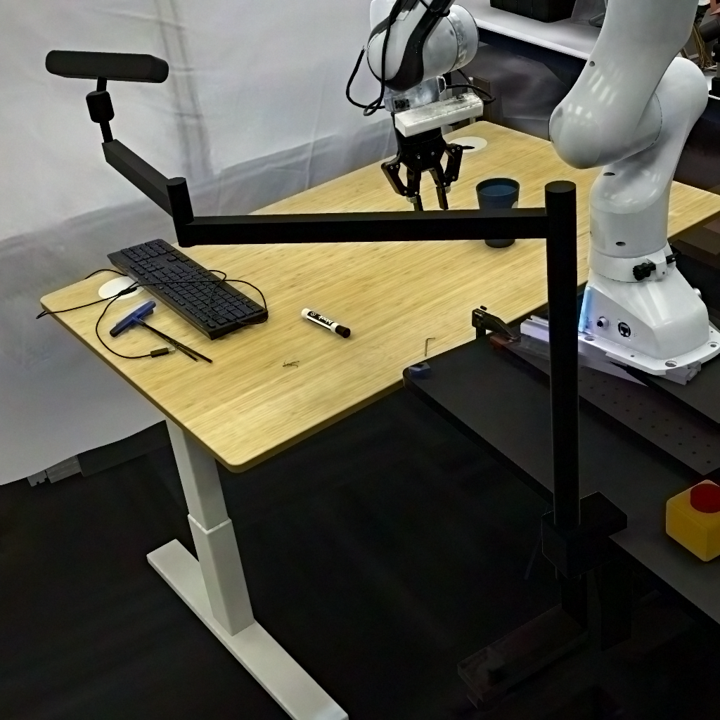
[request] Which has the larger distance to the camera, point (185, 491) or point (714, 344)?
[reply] point (185, 491)
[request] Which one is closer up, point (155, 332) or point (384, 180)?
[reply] point (155, 332)
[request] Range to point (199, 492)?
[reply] approximately 2.05 m
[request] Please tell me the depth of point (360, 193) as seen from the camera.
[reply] approximately 2.41 m
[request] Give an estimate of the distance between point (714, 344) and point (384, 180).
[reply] approximately 1.10 m
